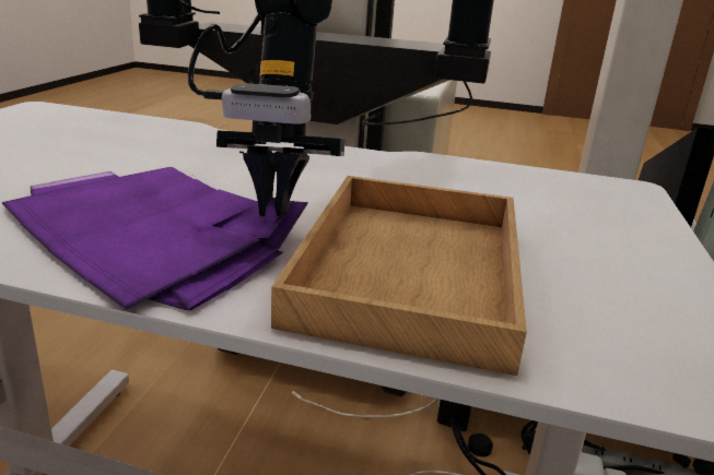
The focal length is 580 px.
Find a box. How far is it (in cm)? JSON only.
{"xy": [469, 305], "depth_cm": 55.6}
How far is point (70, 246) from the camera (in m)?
0.61
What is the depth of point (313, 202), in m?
0.78
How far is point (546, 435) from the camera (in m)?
0.79
